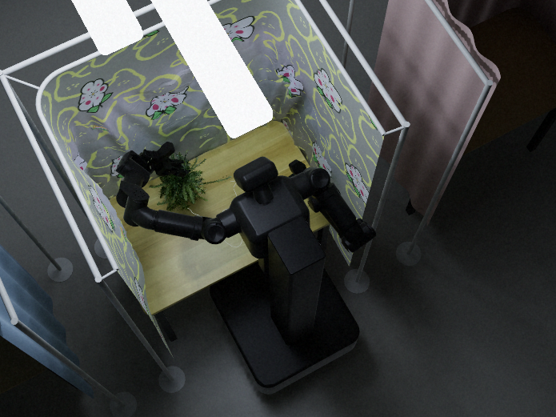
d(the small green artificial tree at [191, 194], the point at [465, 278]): 1.76 m
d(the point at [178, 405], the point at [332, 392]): 0.80 m
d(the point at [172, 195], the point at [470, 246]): 1.84 m
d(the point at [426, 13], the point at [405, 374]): 2.03 m
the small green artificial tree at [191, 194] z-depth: 3.62 m
